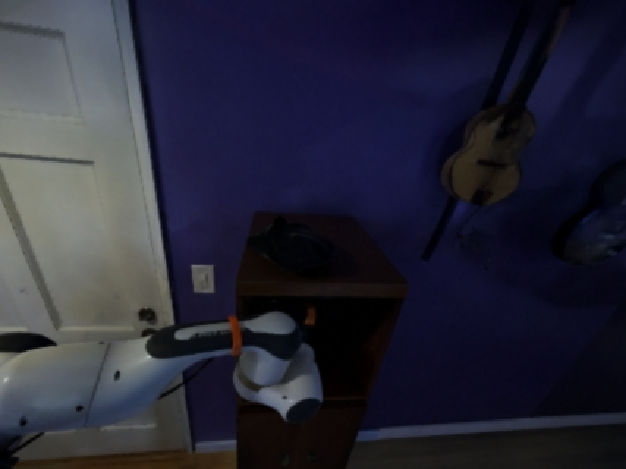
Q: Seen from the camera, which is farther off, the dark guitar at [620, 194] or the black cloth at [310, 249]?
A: dark guitar
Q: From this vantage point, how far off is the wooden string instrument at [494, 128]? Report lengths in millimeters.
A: 712
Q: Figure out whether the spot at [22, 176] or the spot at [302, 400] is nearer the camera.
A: spot at [302, 400]
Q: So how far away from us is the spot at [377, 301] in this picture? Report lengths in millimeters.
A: 628
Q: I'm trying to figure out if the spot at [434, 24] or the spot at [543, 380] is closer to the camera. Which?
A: spot at [434, 24]
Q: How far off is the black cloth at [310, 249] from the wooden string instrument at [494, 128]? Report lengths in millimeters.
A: 675
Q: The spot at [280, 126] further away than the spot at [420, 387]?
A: no
